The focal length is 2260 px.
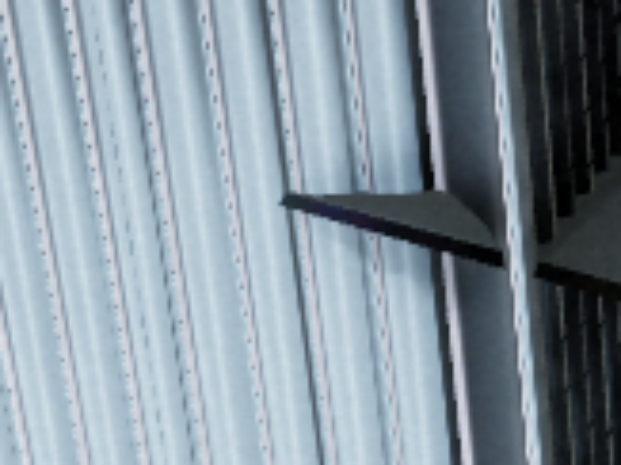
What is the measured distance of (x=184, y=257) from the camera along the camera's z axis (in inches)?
9.23

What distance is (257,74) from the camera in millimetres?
223

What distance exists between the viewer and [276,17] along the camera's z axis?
0.721ft

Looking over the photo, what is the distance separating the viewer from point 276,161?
226mm

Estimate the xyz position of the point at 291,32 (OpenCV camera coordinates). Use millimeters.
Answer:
(-2, -19, 219)

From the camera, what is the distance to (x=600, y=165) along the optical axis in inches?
8.64

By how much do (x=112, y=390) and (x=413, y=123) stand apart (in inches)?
1.95

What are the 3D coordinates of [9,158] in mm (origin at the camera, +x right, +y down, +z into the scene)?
(-31, -8, 238)

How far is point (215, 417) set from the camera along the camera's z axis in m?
0.241

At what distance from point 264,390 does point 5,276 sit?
31mm

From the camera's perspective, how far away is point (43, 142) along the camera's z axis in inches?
9.26

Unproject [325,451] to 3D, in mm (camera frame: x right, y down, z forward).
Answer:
(2, 23, 238)

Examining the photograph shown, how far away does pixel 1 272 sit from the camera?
244 millimetres

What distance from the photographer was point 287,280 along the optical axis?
0.231m
